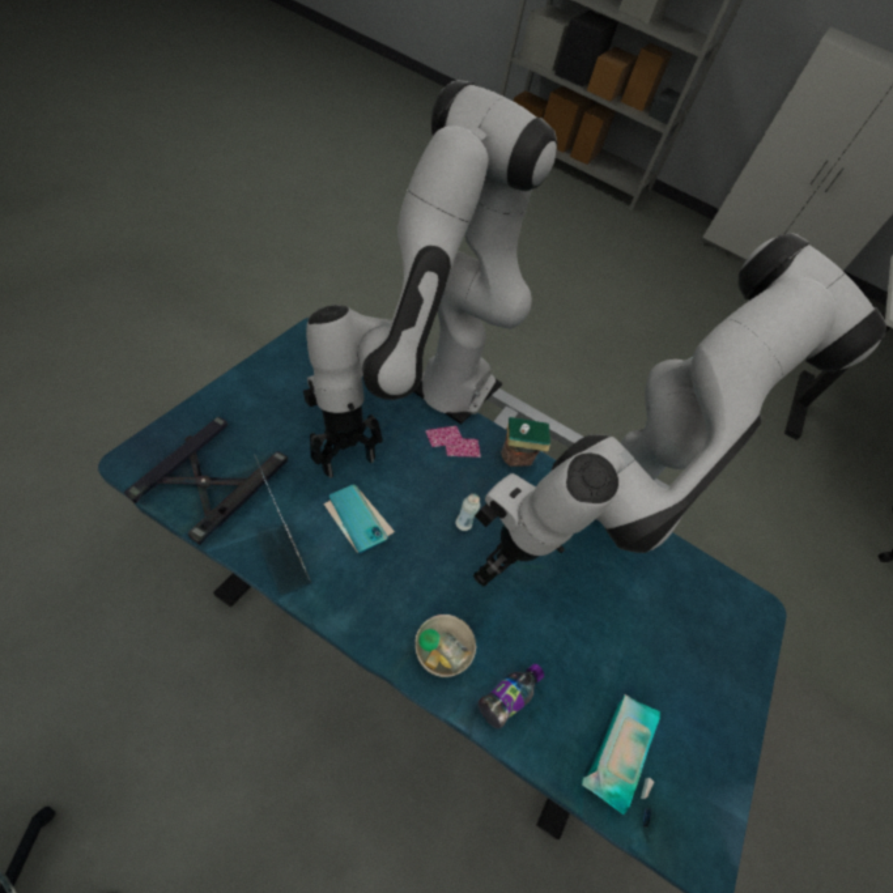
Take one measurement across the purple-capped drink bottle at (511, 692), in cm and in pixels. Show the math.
Physical size ~ 12.1 cm
Edge pixels: (485, 718), (533, 673)
Apparent size = sqrt((533 - 485)**2 + (718 - 673)**2) = 66 px
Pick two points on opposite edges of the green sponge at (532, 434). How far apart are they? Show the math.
Physical size ~ 10.5 cm
Edge pixels: (507, 430), (550, 437)
Apparent size = sqrt((550 - 507)**2 + (437 - 430)**2) = 44 px
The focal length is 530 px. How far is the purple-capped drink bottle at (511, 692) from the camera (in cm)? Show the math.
Distance = focal length * physical size / apparent size = 530 * 12.1 / 66 = 97.2 cm
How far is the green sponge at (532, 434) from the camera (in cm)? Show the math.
Distance = focal length * physical size / apparent size = 530 * 10.5 / 44 = 126.5 cm
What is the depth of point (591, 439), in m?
0.756
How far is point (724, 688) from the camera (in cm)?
112.4
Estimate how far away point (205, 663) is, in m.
1.595
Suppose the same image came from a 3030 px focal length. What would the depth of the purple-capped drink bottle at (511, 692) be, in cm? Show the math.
Distance = focal length * physical size / apparent size = 3030 * 12.1 / 66 = 555.5 cm
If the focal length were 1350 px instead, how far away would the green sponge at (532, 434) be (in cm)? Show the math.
Distance = focal length * physical size / apparent size = 1350 * 10.5 / 44 = 322.2 cm
